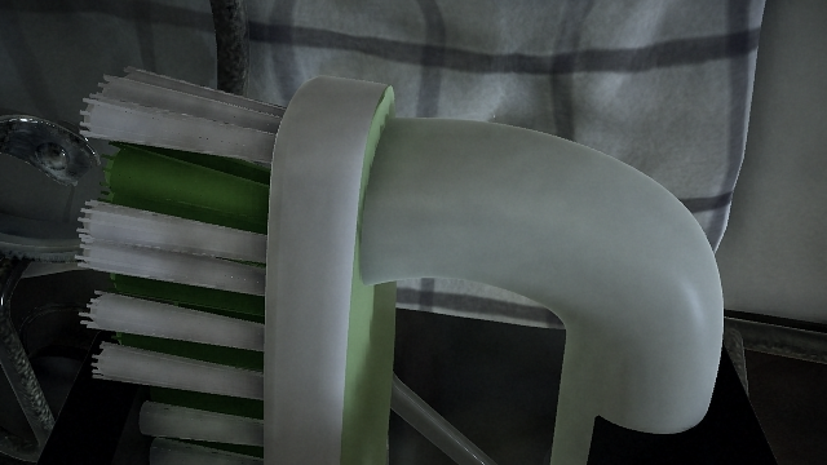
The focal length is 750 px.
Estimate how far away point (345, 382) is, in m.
0.073
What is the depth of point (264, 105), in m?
0.074
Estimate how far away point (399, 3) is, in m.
0.171
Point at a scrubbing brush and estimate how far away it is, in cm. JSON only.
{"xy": [259, 304], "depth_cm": 7.9}
